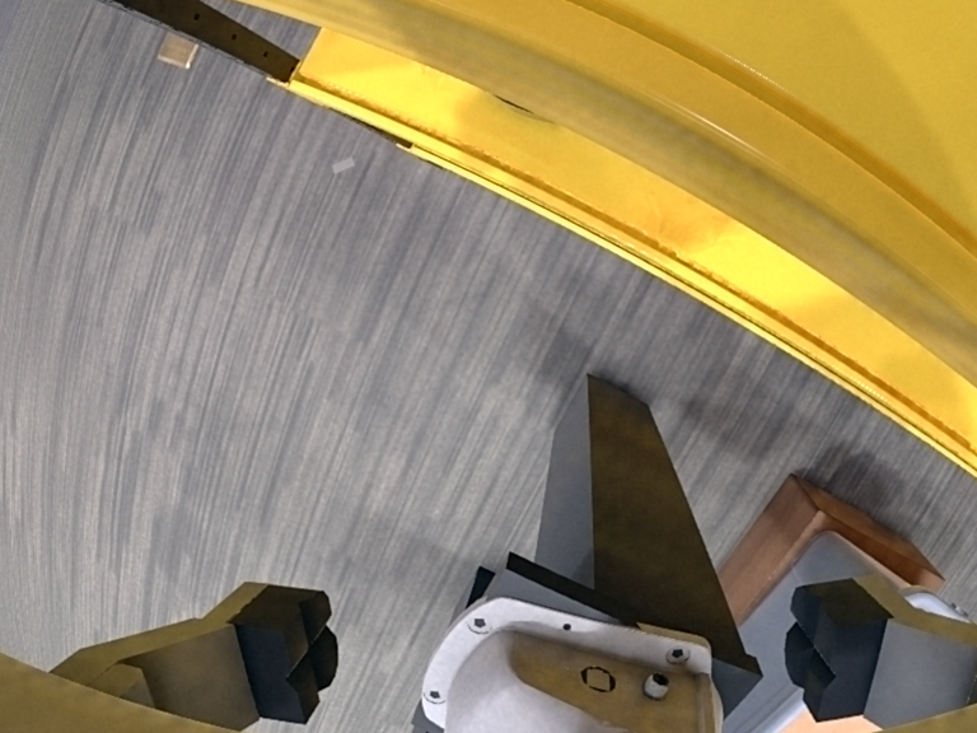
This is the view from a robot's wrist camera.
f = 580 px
Going 60 cm along the direction the fingers point: short of point [747, 283] still?
(1) Yes (2) No
-> 2
If I want the fingers aimed exactly at point [747, 283], how do I shift them without going forward?
(1) right by 16 cm / down by 8 cm (2) right by 16 cm / up by 8 cm (3) left by 16 cm / up by 8 cm (4) left by 16 cm / down by 8 cm
-> 2
If the hand keeps moving straight where it points, how far until the fingertips are level with point [718, 703]?
(1) 24 cm (2) 8 cm (3) 5 cm (4) 14 cm
-> 1
In this image, is point [755, 256] less than 90 cm from the tips of the fingers?
(1) No (2) Yes
-> 2
Lining up with point [718, 703] — what's the left/right and up/down move for the gripper?
(1) left by 11 cm / up by 21 cm (2) right by 11 cm / down by 21 cm (3) left by 11 cm / down by 21 cm (4) right by 11 cm / up by 21 cm
-> 2
